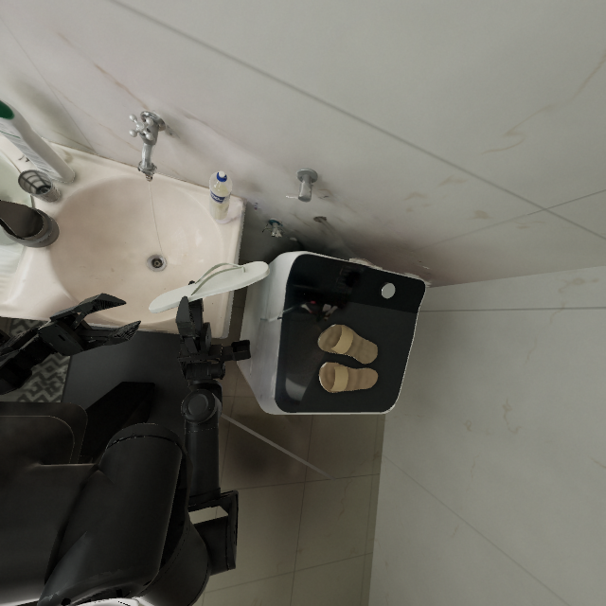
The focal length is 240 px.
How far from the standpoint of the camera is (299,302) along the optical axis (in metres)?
0.85

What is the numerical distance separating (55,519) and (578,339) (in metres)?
1.65

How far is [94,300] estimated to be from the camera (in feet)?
1.60

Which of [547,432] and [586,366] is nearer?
[586,366]

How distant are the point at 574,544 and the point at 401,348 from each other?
104.1 cm

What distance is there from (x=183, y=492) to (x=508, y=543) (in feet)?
5.58

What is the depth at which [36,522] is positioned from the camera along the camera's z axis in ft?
0.68

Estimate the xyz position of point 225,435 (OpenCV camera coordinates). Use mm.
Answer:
(-510, 873, 1616)

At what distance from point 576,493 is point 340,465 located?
1.31 meters

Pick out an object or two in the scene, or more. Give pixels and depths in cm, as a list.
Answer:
- beige sandal (331,376): 89.9 cm
- washing machine (299,376): 87.5 cm
- flip flop (227,281): 51.0 cm
- white cleaner bottle (23,131): 51.0 cm
- clear bottle (217,194): 66.9 cm

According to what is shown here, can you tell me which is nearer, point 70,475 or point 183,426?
point 70,475

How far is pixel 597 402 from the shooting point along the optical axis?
988mm

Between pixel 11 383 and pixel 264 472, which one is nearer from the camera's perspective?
pixel 11 383

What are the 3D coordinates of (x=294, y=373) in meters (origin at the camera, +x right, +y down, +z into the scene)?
(-0.029, 0.250, 0.868)

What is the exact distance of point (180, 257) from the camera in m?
0.93

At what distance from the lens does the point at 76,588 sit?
190 mm

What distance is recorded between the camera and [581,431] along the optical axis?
1.01m

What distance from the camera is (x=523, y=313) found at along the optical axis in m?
1.27
